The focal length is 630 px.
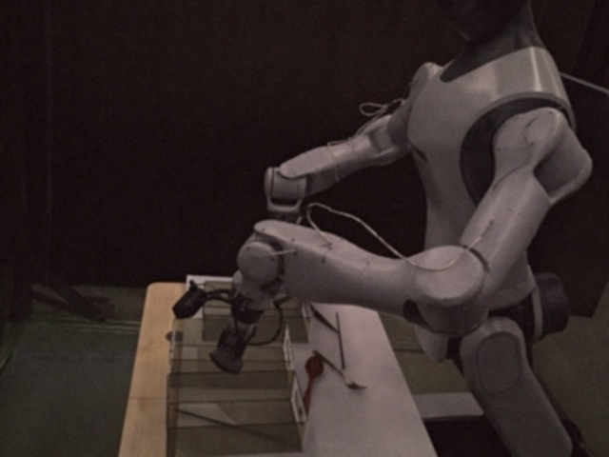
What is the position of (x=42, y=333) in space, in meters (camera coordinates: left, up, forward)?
(1.002, -0.402, 2.415)

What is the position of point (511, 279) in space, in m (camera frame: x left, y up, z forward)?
(-0.414, -0.102, 1.263)

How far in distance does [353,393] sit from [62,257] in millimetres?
1734

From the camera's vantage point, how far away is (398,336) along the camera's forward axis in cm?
271.2

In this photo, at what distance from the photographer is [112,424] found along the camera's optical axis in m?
2.059

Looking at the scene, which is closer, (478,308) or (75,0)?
(478,308)

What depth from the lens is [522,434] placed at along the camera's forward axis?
1.442 metres

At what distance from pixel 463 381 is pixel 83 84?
73.11 inches

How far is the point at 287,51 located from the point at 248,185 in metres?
0.569

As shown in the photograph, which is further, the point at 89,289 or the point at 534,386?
the point at 89,289

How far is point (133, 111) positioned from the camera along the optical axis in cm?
245.8

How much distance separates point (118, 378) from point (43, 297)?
612mm

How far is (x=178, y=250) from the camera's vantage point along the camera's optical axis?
2.713 metres

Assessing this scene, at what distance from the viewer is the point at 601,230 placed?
2.963 meters

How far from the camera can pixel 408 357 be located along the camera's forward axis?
2.590m

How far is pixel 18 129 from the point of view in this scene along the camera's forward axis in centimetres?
211.2

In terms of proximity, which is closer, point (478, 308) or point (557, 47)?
point (478, 308)
